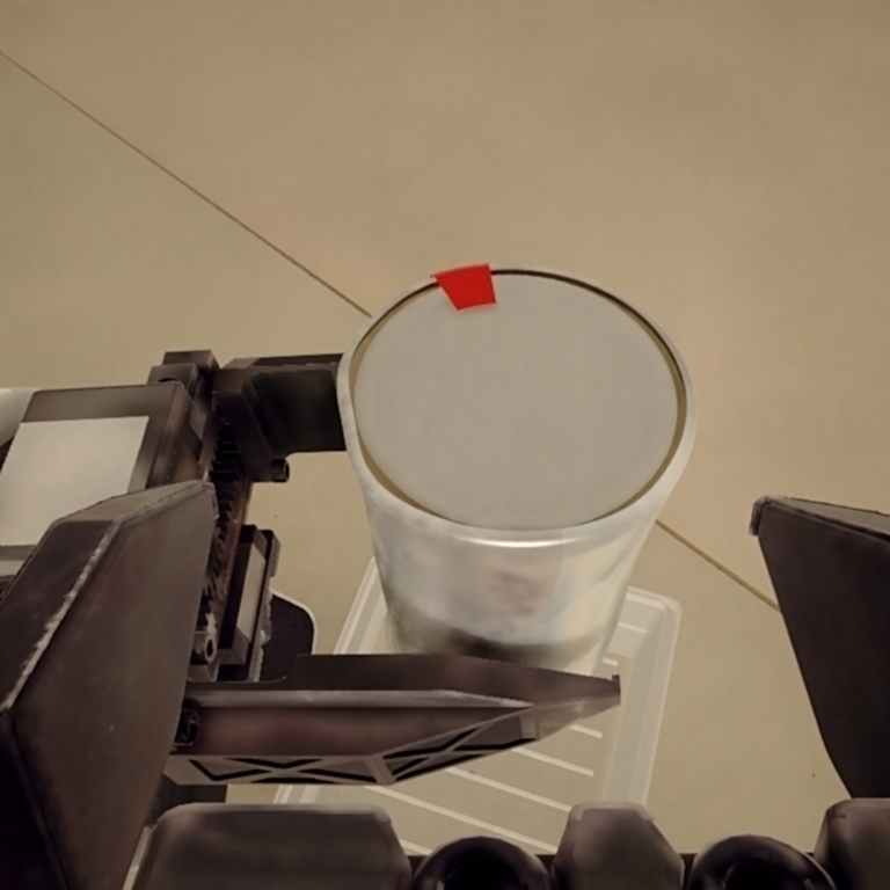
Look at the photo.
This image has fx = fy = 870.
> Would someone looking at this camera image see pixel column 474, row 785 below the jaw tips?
Yes.
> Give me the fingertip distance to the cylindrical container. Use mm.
Around 21mm to the cylindrical container.
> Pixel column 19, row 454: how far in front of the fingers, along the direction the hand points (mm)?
About 34mm, forward only.
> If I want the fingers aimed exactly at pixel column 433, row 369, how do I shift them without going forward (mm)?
Jog 6mm left and 11mm up.
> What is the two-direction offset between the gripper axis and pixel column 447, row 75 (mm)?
Needs 3mm left and 8mm up to point at pixel column 447, row 75.
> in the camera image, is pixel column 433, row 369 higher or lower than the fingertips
In the camera image, pixel column 433, row 369 appears higher than the fingertips.
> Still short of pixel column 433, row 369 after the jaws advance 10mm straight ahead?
Yes
